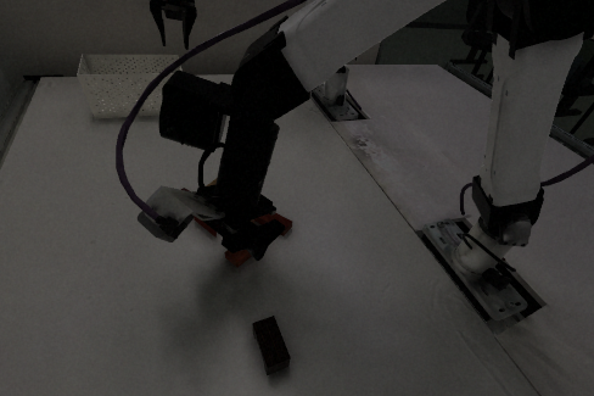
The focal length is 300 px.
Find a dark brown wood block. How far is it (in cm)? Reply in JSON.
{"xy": [273, 361], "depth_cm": 36.0}
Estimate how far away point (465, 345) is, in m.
0.438
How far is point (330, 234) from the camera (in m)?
0.552
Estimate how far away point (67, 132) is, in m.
0.657
